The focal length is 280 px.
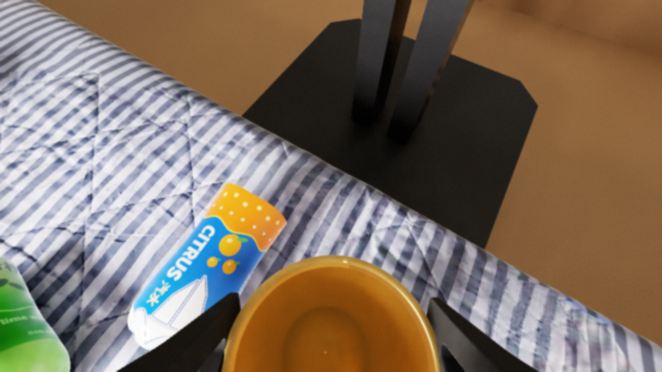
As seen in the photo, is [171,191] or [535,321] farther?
[171,191]

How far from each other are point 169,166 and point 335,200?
188 mm

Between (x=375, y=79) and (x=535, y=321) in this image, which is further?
(x=375, y=79)

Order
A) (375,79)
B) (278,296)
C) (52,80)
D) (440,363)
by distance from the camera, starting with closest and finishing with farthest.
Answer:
(440,363), (278,296), (52,80), (375,79)

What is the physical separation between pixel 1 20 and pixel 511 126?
37.66 inches

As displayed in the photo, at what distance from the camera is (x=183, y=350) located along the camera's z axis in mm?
66

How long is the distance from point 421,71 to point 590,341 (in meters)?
0.40

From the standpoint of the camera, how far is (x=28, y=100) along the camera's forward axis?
345 mm

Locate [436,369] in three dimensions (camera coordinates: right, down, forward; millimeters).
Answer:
(34, 59, 91)

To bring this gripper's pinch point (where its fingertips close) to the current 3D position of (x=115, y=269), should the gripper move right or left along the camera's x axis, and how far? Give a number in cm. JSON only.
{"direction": "left", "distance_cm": 20.2}

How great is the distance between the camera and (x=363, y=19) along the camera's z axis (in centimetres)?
45.0

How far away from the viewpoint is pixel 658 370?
0.23 metres

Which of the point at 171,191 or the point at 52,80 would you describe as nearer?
the point at 171,191

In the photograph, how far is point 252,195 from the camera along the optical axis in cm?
22.6

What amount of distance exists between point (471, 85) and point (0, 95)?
2.858ft

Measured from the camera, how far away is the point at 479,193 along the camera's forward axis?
59.0 cm

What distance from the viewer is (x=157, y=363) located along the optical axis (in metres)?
0.06

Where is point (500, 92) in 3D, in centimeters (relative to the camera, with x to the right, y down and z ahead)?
(43.0, -23.7, 71.3)

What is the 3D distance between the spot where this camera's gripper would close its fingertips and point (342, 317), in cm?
7.1

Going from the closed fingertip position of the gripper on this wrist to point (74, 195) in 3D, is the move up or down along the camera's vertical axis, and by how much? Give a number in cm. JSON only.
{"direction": "up", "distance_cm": 3.5}

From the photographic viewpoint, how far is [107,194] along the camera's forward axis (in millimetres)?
293

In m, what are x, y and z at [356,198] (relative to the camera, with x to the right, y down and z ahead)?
(0.027, 0.013, 0.295)

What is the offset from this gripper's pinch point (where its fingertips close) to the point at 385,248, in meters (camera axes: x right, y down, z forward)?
(0.052, 0.016, 0.171)

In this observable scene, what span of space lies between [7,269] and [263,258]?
0.21 m

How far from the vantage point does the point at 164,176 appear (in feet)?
1.00

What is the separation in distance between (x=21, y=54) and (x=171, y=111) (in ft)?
0.82

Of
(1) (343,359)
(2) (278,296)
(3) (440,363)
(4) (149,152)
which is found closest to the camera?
(3) (440,363)
